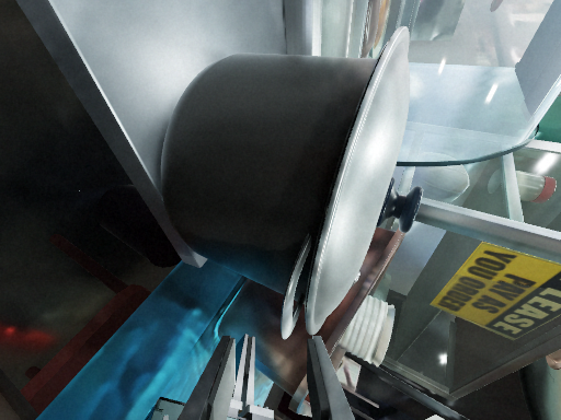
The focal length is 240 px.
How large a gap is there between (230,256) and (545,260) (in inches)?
21.49

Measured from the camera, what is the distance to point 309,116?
7.26 inches

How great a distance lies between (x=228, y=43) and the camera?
30.3 centimetres

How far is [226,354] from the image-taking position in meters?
0.107

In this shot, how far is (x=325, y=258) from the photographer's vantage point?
17.0 centimetres

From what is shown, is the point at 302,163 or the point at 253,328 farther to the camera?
the point at 253,328

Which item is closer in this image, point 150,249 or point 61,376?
point 61,376

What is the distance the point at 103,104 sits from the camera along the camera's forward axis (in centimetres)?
20.6

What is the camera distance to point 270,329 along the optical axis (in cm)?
38.1

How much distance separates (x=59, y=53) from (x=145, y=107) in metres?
0.066

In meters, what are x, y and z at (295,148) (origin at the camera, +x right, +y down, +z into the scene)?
(0.011, -0.047, 0.183)

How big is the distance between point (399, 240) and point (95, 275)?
2.833 feet

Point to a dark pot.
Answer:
(240, 152)

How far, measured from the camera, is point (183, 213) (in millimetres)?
246

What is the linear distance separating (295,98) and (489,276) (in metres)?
0.564

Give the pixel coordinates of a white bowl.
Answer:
[382,345]

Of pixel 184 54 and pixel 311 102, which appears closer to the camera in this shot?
pixel 311 102

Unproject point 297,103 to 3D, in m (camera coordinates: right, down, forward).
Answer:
(0.014, -0.086, 0.192)

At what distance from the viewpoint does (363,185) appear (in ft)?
0.550
